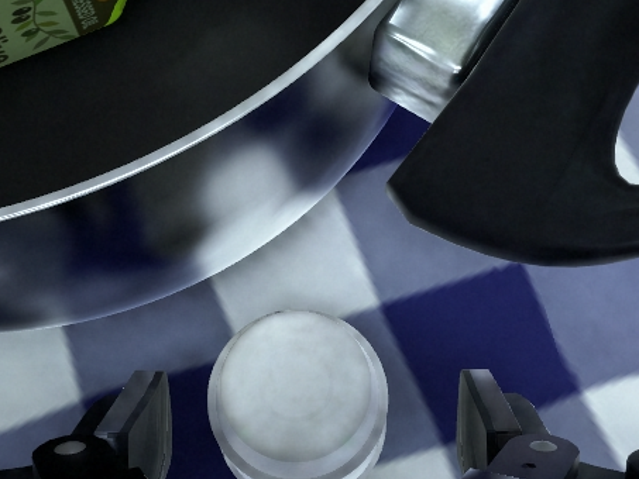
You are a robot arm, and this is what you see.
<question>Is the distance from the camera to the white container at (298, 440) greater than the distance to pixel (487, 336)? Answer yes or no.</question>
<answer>no</answer>
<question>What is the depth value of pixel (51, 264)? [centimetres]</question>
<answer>15.7 cm</answer>
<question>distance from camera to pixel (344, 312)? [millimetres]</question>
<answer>235 mm</answer>
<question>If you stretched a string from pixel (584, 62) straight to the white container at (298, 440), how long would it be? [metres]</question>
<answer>0.084 m</answer>
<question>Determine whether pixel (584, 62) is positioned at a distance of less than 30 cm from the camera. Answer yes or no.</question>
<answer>yes</answer>
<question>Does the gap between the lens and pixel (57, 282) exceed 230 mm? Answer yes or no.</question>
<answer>no</answer>
